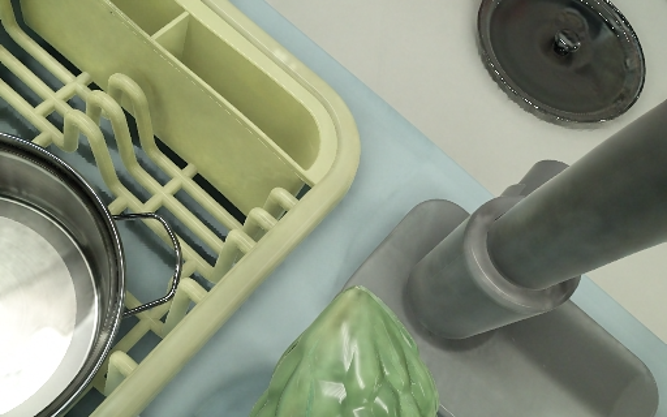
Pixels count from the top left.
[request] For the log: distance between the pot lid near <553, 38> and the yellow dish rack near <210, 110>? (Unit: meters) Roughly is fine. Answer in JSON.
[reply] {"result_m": 0.24}
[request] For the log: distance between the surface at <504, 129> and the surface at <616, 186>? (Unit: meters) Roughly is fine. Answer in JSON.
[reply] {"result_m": 0.27}
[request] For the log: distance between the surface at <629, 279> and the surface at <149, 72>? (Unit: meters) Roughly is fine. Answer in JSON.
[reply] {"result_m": 0.24}
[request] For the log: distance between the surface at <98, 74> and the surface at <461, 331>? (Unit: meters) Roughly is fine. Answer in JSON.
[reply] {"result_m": 0.15}
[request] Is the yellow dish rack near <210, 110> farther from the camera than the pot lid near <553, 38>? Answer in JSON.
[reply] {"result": false}
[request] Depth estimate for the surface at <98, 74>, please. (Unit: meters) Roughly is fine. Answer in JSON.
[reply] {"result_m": 0.25}
